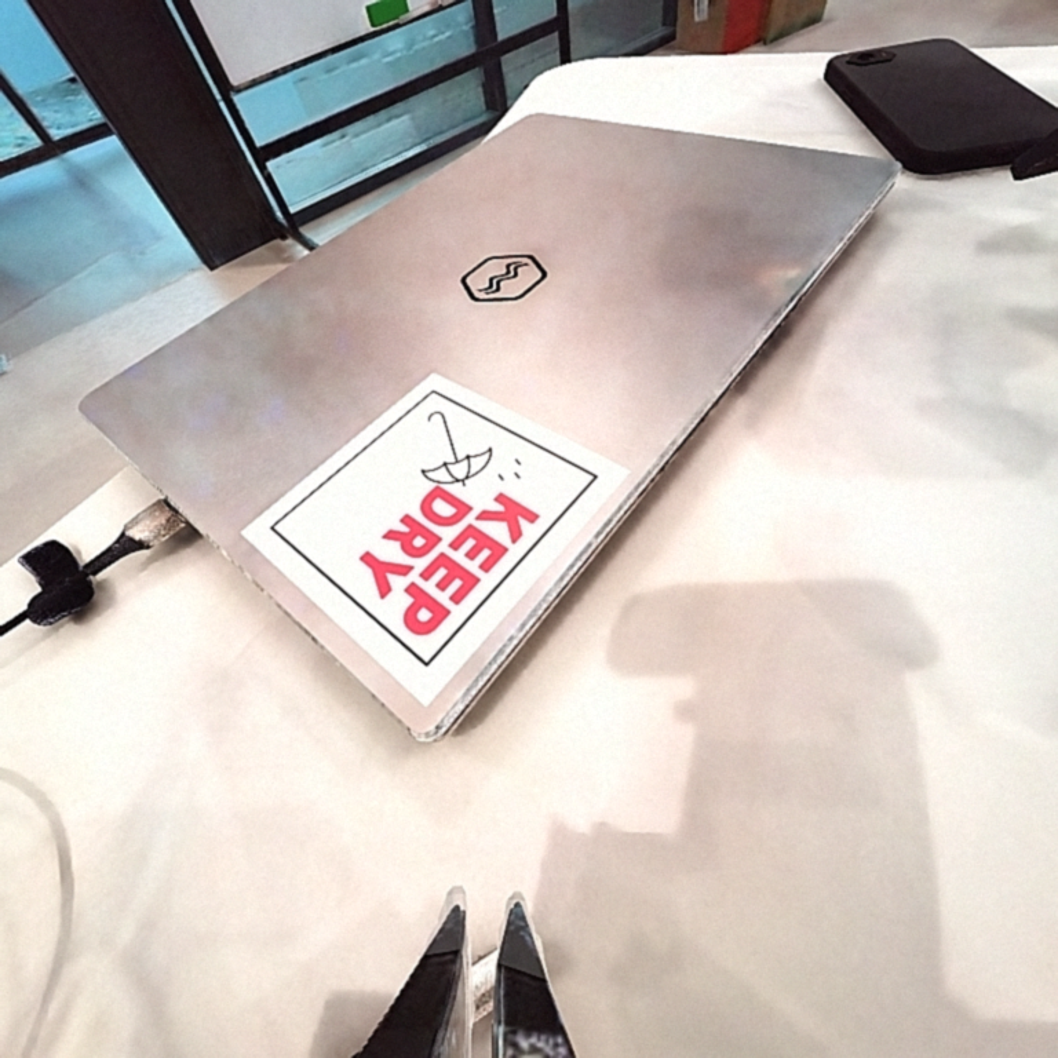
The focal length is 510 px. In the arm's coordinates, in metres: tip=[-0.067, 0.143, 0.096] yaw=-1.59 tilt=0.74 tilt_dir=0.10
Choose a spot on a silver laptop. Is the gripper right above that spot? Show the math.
Silver laptop: at (378, 471)
Going straight down, the gripper lands at: (518, 919)
Gap right in the image ≈ -0.042 m
Gap up in the image ≈ 0.122 m
Image right, in the arm's axes = (cos(yaw), sin(yaw)) = (cos(-1.59), sin(-1.59)) = (-0.019, -1.000)
Image up, in the arm's axes = (-sin(yaw), cos(yaw)) = (1.000, -0.019)
Move = gap right × image right + gap up × image up = -0.042 × (-0.019, -1.000) + 0.122 × (1.000, -0.019) = (0.123, 0.040) m
Target = tip + move = (-0.067, 0.143) + (0.123, 0.040) = (0.056, 0.183) m
Distance to move = √(0.123² + 0.040²) = 0.129 m
Lined up (within 0.02 m)? 0.129 ≥ 0.02, so no
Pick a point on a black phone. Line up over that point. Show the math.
Black phone: at (944, 101)
Going straight down, the gripper lands at: (518, 919)
Gap right in the image ≈ 0.252 m
Gap up in the image ≈ 0.363 m
Image right, in the arm's axes = (cos(yaw), sin(yaw)) = (cos(-1.59), sin(-1.59)) = (-0.019, -1.000)
Image up, in the arm's axes = (-sin(yaw), cos(yaw)) = (1.000, -0.019)
Move = gap right × image right + gap up × image up = 0.252 × (-0.019, -1.000) + 0.363 × (1.000, -0.019) = (0.358, -0.259) m
Target = tip + move = (-0.067, 0.143) + (0.358, -0.259) = (0.291, -0.116) m
Distance to move = √(0.358² + (-0.259)²) = 0.442 m
Lined up before moving (within 0.02 m)? 0.442 ≥ 0.02, so no
